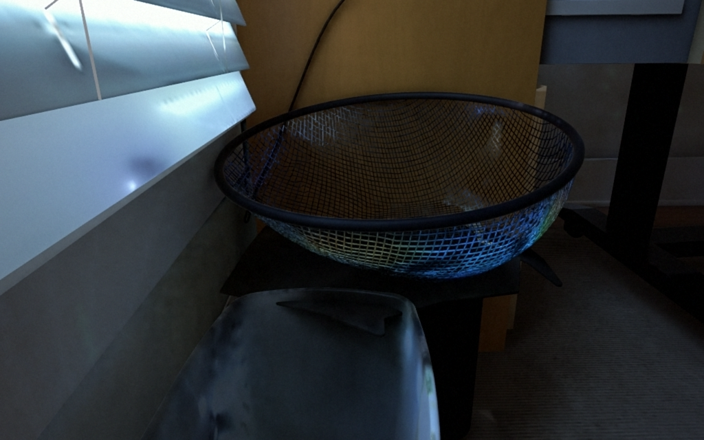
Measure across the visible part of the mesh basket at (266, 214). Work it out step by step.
Real size ≈ 34.8 cm
Edge pixels: (213, 178), (569, 192)
Apparent size = √((569 - 213)² + (192 - 178)²) = 356 px
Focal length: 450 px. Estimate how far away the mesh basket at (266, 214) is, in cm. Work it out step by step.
Distance from the camera = focal length × real size / apparent size = 450 × 34.8 / 356 = 44.0 cm
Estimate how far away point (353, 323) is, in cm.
44.1
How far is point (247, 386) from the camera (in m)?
0.48
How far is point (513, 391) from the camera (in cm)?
74.8
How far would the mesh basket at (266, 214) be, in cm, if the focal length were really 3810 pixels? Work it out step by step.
Distance from the camera = focal length × real size / apparent size = 3810 × 34.8 / 356 = 372.4 cm
